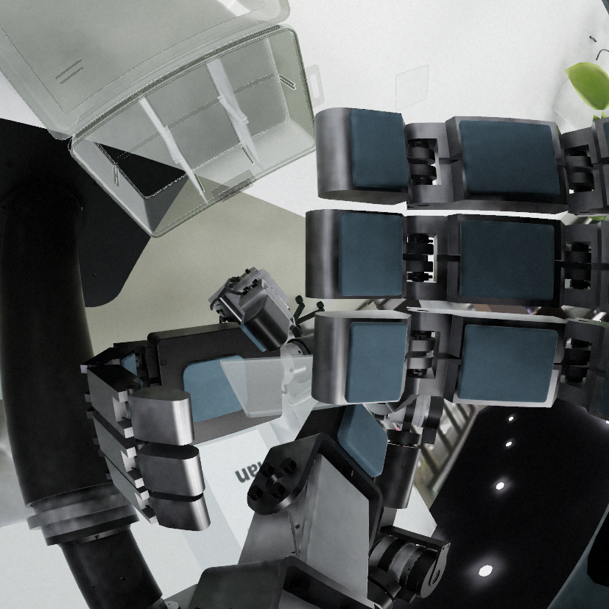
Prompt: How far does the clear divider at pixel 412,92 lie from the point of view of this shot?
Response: 305mm

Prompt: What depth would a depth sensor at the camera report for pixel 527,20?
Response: 248mm

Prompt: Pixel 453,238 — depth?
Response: 91mm

